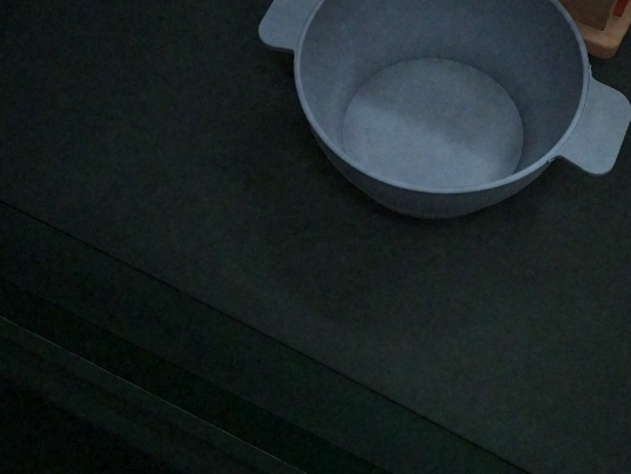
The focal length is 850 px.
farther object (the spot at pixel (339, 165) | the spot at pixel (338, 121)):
the spot at pixel (338, 121)
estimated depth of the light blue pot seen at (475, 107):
397 millimetres
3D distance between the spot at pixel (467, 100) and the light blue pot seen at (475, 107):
5 millimetres
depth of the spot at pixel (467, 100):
399 millimetres
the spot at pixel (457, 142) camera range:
390 millimetres
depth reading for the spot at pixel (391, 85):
405 millimetres
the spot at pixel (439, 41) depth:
403 millimetres
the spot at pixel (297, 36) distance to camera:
353 millimetres
